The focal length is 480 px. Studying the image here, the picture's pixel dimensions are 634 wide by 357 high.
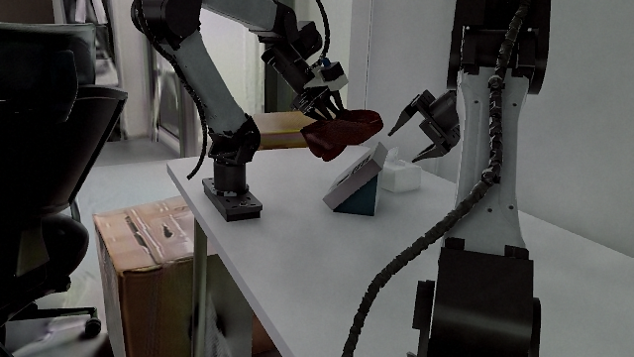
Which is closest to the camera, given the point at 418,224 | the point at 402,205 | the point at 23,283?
the point at 418,224

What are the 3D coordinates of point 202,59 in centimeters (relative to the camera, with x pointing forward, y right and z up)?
(80.2, -19.0, 19.8)

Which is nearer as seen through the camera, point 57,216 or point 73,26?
point 73,26

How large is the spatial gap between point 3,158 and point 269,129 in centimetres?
69.7

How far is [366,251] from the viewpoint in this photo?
0.768 meters

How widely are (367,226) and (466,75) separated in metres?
0.451

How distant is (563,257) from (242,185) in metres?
0.570

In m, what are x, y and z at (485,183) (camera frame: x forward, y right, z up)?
(0.383, 0.134, -0.004)

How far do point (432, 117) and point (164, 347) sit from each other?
0.983 metres

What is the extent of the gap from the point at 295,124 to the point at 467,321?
3.979 feet

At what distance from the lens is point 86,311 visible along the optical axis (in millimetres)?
1709

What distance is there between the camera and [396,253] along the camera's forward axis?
0.765 meters

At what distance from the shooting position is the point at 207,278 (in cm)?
133.5

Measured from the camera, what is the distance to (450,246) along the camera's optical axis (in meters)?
0.370

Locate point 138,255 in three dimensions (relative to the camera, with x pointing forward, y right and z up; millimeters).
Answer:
(1318, -488, -209)

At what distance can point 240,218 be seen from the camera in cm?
87.4

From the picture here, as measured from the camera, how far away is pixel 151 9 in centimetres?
72.6

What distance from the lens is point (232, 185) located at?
0.914 metres

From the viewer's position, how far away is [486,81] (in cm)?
45.1

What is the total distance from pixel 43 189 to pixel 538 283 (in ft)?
3.780

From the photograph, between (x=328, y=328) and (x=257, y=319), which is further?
(x=257, y=319)

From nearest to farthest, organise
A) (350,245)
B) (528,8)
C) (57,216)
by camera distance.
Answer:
(528,8) → (350,245) → (57,216)

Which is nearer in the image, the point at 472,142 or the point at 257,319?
the point at 472,142
